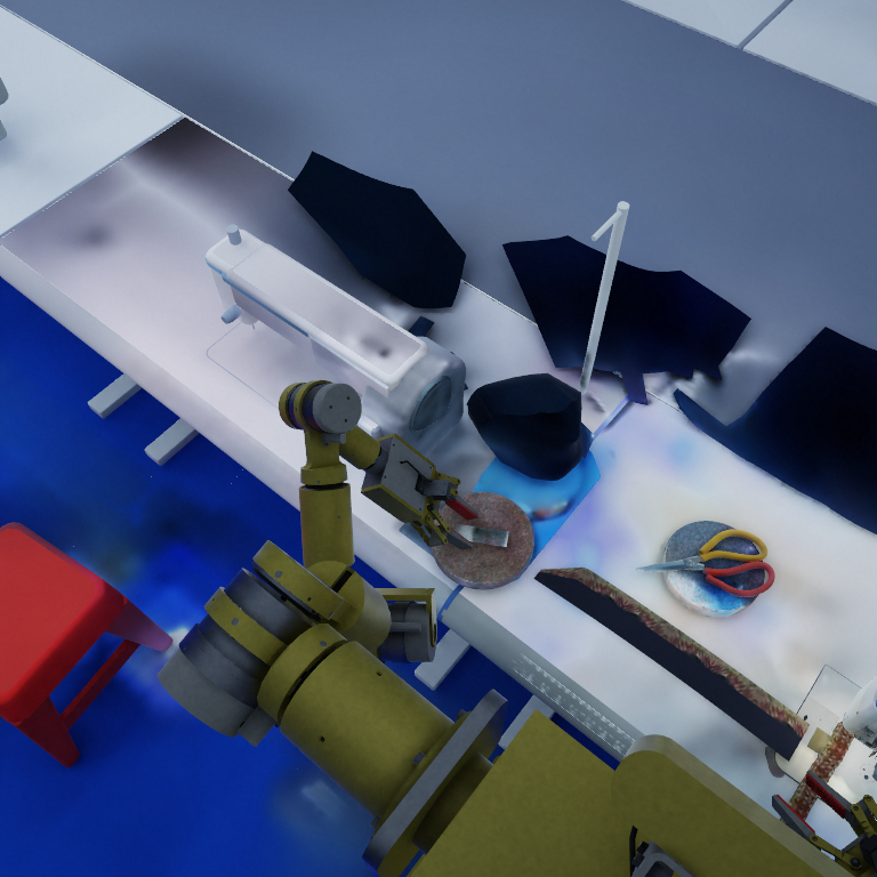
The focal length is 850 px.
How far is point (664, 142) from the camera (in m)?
1.870
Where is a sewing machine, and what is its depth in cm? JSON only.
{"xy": [432, 403], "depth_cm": 130.7}
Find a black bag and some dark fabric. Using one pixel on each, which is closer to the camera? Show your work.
Black bag: pixel (545, 404), depth: about 127.5 cm
Dark fabric: pixel (411, 264), depth: about 160.9 cm
Comparison: 127.5 < 160.9
Closer to the camera: black bag
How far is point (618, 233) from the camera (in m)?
1.180
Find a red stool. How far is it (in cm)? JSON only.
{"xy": [46, 598], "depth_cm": 172.6}
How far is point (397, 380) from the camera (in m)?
1.268
